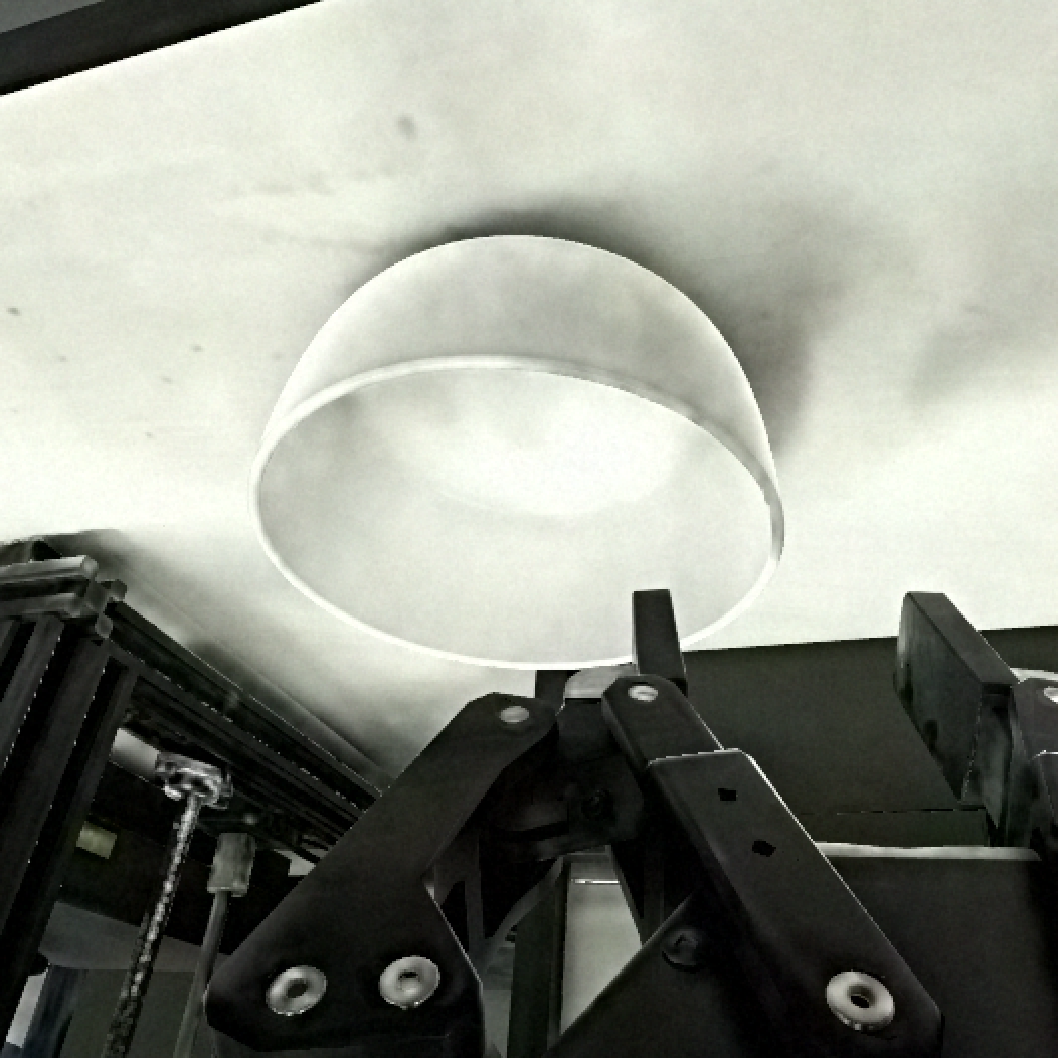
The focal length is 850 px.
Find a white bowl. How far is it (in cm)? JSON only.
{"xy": [447, 469], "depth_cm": 23.9}
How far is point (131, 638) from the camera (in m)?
0.295
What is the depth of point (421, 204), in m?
0.175
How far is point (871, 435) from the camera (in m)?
0.225
